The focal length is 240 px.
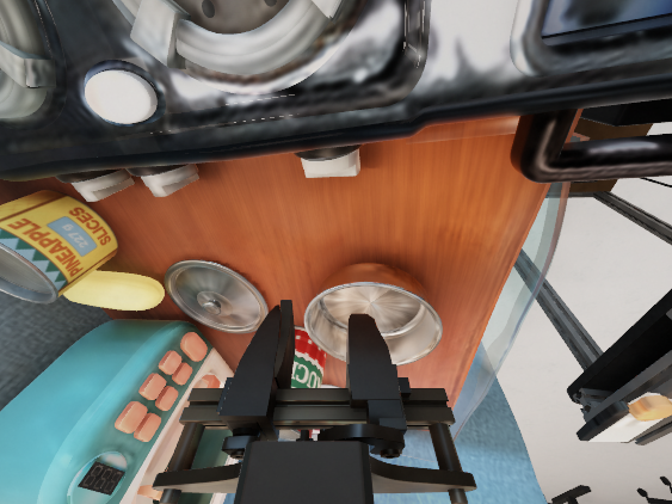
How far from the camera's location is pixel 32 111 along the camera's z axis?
0.321 feet

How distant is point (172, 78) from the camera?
8.6 cm

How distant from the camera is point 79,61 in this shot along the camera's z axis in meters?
0.09

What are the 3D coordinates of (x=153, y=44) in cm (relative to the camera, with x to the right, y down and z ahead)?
(-5.5, -6.2, 7.2)

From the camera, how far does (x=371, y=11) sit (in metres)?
0.07

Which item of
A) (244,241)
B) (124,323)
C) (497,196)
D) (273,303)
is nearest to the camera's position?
(497,196)

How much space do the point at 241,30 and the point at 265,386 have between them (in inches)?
4.58

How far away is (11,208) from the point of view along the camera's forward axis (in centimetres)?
15.2

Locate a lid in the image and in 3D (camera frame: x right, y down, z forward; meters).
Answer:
(189, 284), at (-0.133, 0.030, 0.215)

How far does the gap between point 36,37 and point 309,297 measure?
0.19m

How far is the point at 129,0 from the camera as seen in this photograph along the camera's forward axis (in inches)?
2.71

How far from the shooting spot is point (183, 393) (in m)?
0.24

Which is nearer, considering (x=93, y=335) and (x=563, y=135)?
(x=563, y=135)

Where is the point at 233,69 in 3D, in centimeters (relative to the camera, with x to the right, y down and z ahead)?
(-3.3, -5.8, 7.6)

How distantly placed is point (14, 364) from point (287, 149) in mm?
326

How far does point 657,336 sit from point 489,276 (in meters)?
0.17

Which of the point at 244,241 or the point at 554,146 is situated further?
the point at 244,241

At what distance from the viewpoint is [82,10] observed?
0.254 ft
